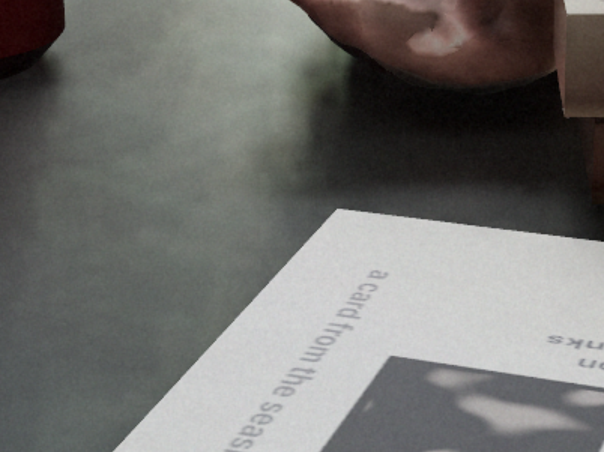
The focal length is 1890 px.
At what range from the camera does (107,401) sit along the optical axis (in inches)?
13.80

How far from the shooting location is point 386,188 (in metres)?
0.447

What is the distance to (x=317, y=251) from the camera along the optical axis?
1.338 ft

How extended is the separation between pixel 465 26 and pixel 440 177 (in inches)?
1.58

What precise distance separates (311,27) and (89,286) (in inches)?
7.56

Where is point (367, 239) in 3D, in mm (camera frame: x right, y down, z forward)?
(14, 3, 413)

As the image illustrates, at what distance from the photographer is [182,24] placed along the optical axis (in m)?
0.578

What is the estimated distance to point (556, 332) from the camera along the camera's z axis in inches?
14.49

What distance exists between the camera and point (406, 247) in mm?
409

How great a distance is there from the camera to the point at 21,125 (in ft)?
1.629

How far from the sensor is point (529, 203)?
1.431ft

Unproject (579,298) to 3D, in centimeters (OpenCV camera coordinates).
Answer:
(5.6, 1.5, 38.3)

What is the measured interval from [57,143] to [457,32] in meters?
0.105

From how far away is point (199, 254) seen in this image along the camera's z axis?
41.4 centimetres

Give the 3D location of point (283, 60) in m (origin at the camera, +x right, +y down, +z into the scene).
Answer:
(-0.005, -0.047, 0.542)
